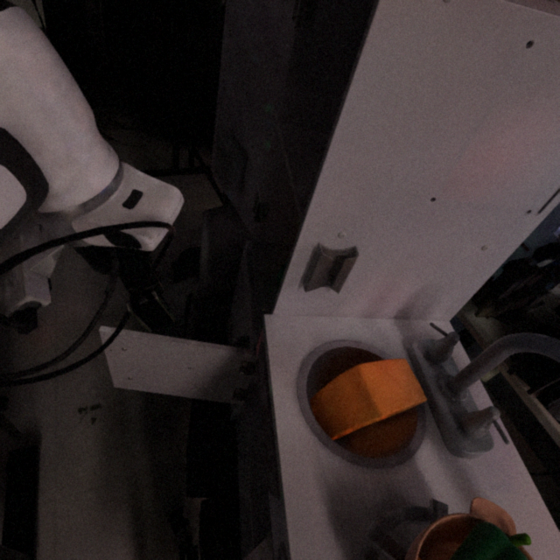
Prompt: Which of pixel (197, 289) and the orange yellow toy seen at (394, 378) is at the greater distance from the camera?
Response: pixel (197, 289)

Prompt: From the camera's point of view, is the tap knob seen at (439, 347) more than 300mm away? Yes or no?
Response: yes

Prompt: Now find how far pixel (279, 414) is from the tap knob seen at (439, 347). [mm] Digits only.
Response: 229

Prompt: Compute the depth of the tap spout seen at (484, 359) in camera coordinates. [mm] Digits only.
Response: 416

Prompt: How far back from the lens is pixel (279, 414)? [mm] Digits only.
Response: 420

